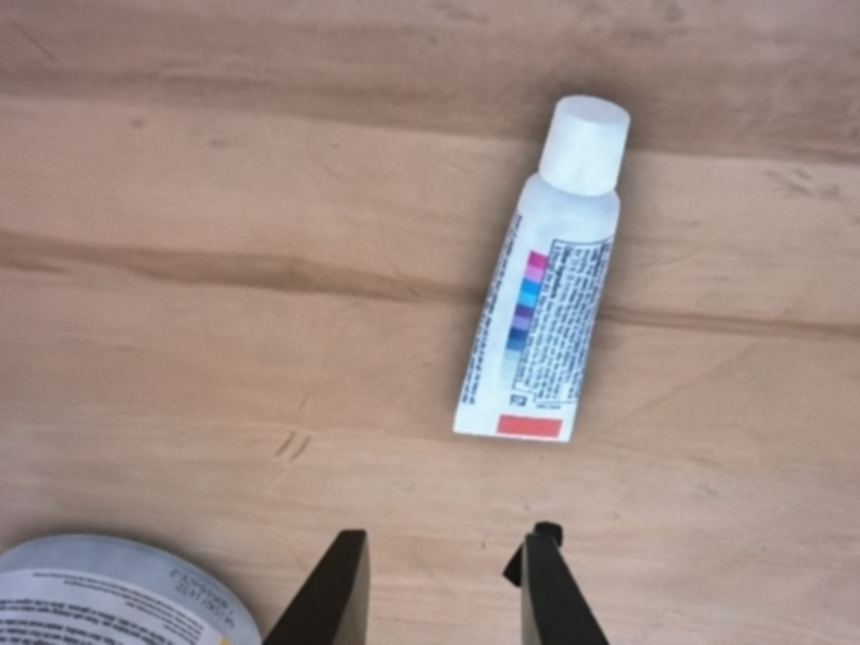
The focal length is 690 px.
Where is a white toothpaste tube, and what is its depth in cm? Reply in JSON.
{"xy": [538, 354], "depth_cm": 17.7}
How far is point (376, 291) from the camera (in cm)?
18.6
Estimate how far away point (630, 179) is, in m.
0.165
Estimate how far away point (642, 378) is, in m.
0.196
